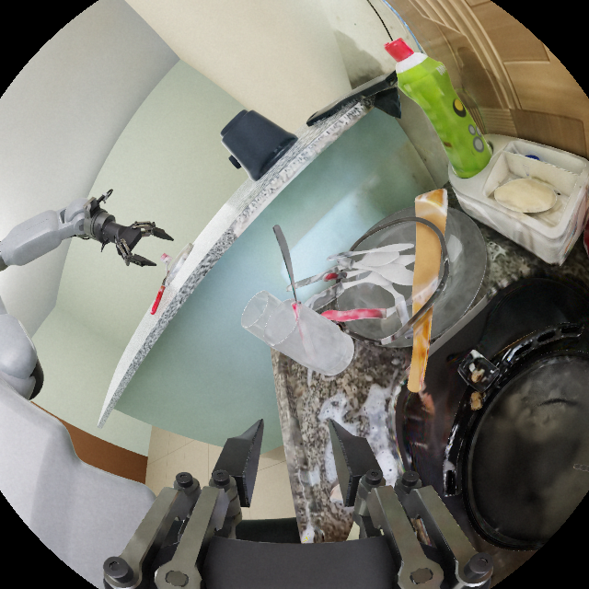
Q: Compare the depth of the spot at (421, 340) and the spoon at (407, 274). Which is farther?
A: spoon at (407, 274)
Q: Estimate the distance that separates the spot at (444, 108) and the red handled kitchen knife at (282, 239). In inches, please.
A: 10.2
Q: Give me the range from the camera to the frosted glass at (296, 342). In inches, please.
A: 10.9
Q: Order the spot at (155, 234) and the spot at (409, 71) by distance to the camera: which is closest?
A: spot at (409, 71)
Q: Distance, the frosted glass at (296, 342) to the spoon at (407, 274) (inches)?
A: 7.2
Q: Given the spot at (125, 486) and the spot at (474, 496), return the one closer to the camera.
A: spot at (474, 496)
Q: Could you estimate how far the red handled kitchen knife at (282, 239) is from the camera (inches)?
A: 9.8
